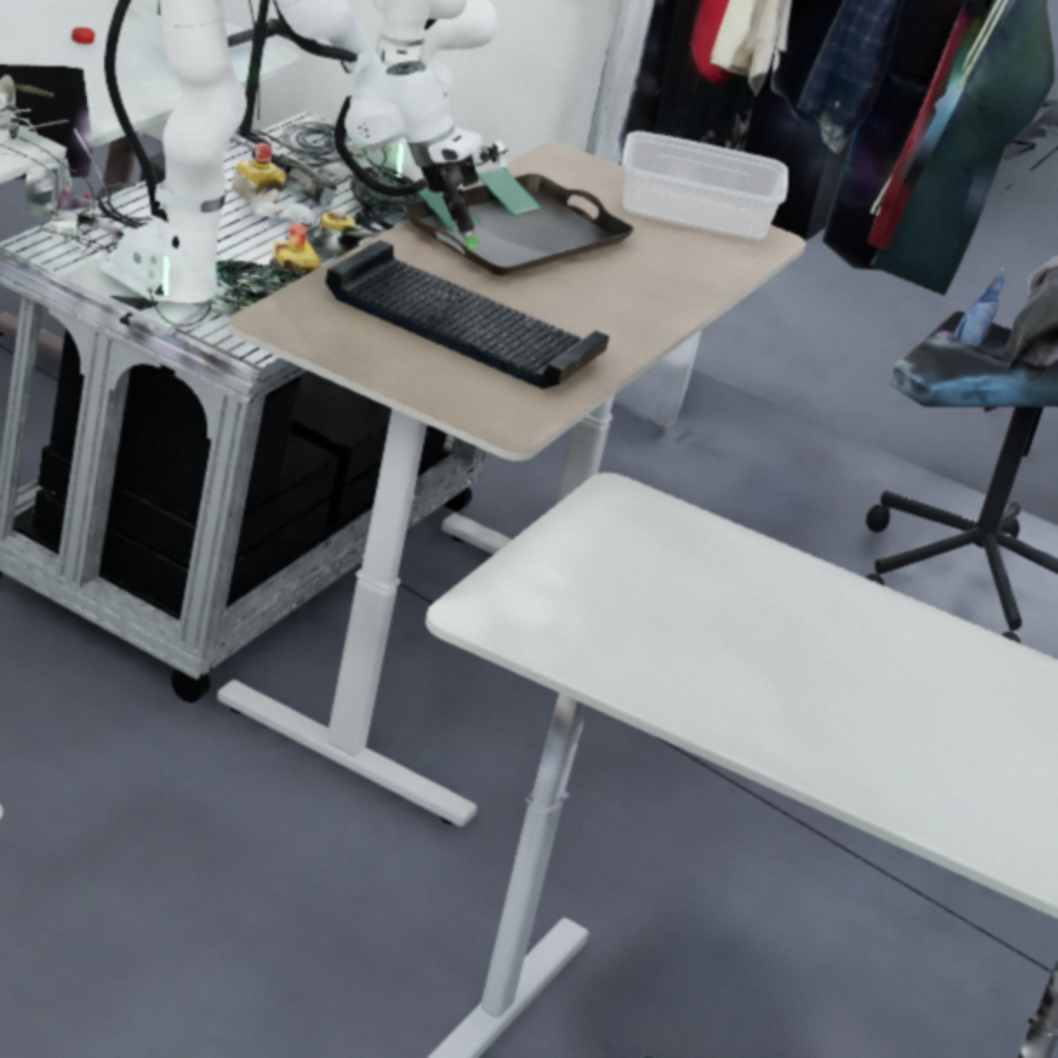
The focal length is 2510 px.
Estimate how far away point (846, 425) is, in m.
6.29
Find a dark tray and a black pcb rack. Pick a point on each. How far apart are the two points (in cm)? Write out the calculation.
Dark tray: at (508, 242), depth ≈ 477.9 cm
Black pcb rack: at (549, 350), depth ≈ 437.9 cm
Gap in the image plane ≈ 21.8 cm
Depth gap = 477.9 - 437.9 = 40.0 cm
Distance = √(gap in the image plane² + depth gap²) = √(21.8² + 40.0²) = 45.6 cm
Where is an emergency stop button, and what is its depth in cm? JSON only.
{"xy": [261, 181], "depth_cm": 504.1}
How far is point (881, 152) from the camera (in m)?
6.01
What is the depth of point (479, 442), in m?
4.11
